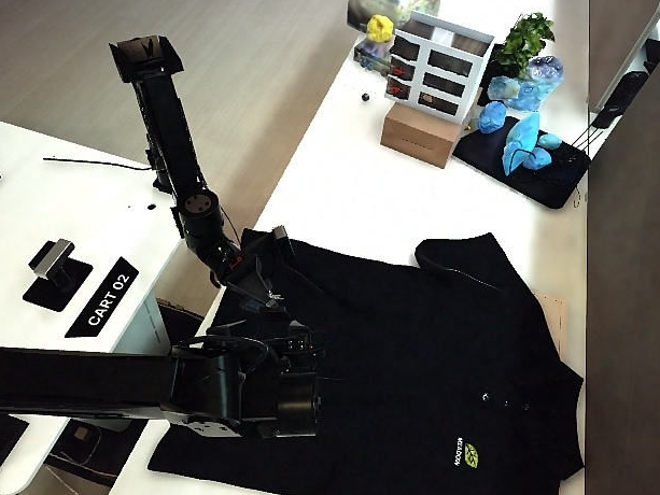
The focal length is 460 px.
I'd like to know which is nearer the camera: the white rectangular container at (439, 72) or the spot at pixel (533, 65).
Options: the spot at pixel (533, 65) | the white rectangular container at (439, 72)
the white rectangular container at (439, 72)
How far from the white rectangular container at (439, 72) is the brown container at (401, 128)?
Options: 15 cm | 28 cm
15 cm
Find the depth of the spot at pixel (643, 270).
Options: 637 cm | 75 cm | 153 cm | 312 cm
75 cm
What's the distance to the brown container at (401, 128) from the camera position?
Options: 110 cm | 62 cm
110 cm
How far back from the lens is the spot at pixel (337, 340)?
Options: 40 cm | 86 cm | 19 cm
86 cm
